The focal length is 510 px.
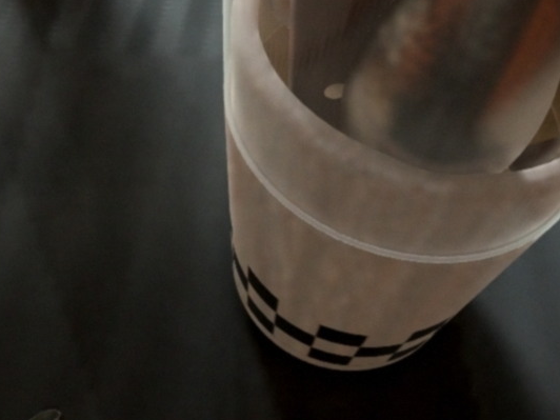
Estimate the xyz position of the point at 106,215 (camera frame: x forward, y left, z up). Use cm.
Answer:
(26.5, 8.6, -0.2)

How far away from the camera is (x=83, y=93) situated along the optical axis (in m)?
0.302

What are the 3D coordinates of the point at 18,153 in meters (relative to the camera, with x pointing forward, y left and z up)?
(0.279, 0.135, 0.030)

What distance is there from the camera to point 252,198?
145 mm

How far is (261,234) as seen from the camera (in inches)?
6.10

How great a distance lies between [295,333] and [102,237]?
11.5 cm

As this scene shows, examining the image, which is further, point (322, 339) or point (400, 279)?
point (322, 339)

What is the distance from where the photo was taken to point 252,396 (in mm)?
226

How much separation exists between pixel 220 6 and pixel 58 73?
0.370 feet

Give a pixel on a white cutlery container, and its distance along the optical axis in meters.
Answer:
(339, 300), 0.155 meters

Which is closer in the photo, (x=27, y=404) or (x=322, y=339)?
(x=322, y=339)

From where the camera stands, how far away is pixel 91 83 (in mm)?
306

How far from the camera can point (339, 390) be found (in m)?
0.230

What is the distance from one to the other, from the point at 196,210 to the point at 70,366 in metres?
0.091

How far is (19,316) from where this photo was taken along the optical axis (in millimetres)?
238

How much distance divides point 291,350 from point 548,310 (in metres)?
0.139

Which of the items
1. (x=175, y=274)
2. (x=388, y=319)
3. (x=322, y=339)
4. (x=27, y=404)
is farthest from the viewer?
(x=175, y=274)

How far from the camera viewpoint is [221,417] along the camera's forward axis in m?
0.222
